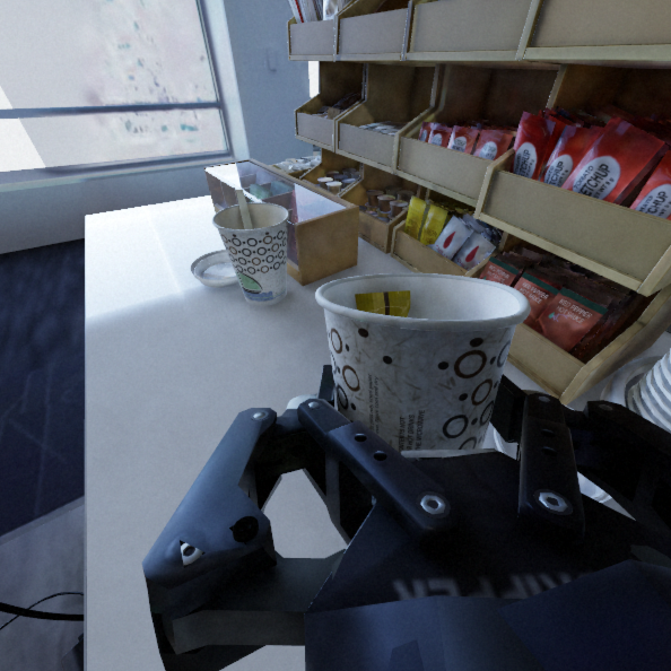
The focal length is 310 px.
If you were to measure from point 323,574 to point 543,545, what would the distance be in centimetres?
4.6

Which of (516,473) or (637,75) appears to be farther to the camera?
(637,75)

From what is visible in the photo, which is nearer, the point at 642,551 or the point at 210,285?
the point at 642,551

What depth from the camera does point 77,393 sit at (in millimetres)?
1412

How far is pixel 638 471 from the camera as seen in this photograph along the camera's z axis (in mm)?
100

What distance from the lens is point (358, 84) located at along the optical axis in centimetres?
62.9

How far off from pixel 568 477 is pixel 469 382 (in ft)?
0.118

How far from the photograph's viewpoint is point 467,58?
0.917 feet

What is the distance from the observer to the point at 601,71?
0.859 feet

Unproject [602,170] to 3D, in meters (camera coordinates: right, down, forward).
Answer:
(0.208, -0.130, 0.220)

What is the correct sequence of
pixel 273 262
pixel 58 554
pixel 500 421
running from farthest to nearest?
pixel 58 554 → pixel 273 262 → pixel 500 421

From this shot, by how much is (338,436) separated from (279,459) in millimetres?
31

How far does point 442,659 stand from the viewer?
33mm

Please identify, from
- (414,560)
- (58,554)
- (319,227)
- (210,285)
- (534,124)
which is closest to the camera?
(414,560)

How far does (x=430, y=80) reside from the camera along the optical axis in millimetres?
493

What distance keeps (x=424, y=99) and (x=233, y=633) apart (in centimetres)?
68.6

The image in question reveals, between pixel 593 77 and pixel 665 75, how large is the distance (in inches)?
2.54

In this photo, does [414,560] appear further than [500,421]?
No

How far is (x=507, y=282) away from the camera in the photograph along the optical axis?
335 mm

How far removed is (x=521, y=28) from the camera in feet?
0.774

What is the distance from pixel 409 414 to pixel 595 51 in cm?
27.0

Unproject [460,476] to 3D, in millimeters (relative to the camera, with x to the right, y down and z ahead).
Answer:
(34, 37, 84)

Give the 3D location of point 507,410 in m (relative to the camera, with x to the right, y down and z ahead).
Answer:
(0.071, 0.030, 0.125)
